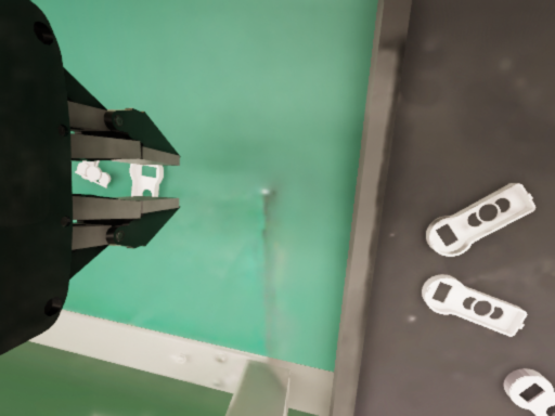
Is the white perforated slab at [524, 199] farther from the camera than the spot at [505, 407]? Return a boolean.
False
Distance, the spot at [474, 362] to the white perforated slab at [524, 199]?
About 0.110 metres
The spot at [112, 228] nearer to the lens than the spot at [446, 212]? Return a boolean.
True
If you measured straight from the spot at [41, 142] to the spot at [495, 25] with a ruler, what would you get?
About 0.211 metres
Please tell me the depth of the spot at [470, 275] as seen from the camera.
About 0.164 metres
